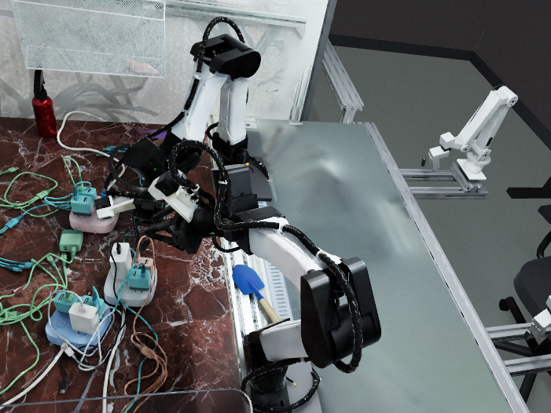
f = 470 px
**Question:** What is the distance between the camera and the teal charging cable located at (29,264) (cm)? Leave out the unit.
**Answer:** 105.4

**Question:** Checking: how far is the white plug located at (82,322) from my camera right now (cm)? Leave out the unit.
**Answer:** 90.9

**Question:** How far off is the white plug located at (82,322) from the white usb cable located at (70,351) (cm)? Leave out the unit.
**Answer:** 6.4

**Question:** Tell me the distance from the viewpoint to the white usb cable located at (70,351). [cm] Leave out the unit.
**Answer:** 92.1

